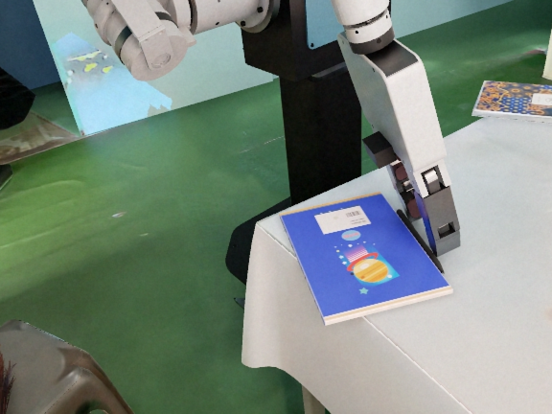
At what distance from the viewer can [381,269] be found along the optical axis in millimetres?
664

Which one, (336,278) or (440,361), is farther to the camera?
(336,278)

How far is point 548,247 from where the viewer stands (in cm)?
67.9

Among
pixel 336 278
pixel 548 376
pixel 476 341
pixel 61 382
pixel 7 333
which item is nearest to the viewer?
pixel 548 376

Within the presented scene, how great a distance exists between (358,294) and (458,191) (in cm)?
28.0

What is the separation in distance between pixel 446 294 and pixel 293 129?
67.9 centimetres

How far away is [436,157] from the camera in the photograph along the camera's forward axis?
0.546 m

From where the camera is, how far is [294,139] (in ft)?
4.045

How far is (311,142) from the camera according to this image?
3.885 ft

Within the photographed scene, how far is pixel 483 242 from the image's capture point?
69.8 centimetres

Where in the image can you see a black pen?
[410,227]

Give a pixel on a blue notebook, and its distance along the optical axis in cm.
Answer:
(387, 271), 66.0 cm

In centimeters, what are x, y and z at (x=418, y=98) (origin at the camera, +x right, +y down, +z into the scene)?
(13.9, -10.6, 50.2)

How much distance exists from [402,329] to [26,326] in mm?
756

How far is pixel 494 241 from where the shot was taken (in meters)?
0.698

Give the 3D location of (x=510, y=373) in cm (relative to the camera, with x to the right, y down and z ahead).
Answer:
(24.2, 17.2, 53.3)

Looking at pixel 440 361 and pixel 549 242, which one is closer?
pixel 440 361

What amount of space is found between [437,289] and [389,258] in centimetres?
7.8

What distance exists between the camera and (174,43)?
0.810 meters
